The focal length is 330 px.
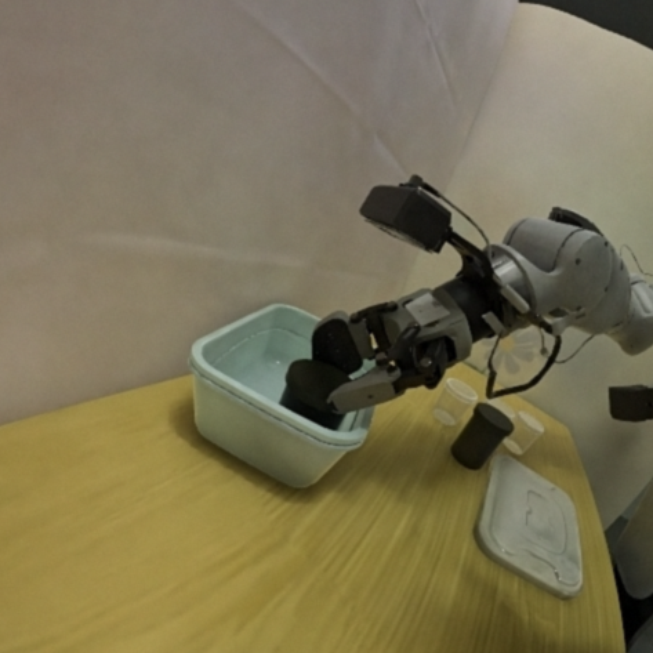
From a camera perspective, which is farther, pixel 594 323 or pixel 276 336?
pixel 276 336

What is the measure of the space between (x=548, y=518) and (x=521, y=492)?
2.17 inches

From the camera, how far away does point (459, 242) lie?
0.20 m

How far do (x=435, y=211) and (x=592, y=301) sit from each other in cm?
19.4

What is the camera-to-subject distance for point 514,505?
316mm

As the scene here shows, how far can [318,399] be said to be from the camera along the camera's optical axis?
0.24 metres

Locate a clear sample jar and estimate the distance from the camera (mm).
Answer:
(454, 402), 459 mm

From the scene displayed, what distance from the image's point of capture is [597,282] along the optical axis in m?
0.23

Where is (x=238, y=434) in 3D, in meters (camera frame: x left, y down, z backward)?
(0.071, 0.086, -0.250)

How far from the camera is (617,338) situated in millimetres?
361

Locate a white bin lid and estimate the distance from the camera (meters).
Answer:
[521,534], 0.270 meters

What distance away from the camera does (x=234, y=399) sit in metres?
0.23

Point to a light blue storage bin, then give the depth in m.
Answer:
(247,377), 0.378 m

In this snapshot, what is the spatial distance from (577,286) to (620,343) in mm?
290

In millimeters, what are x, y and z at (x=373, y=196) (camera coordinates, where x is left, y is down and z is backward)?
(-32, -89, -216)

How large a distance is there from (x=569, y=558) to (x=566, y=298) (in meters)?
0.30

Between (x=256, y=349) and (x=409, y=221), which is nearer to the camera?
(x=409, y=221)

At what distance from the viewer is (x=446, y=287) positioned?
25.3 cm

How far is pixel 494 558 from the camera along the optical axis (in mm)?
241

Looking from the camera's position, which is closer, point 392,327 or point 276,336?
point 392,327

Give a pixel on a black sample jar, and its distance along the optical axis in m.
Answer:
(488, 431), 0.365 m
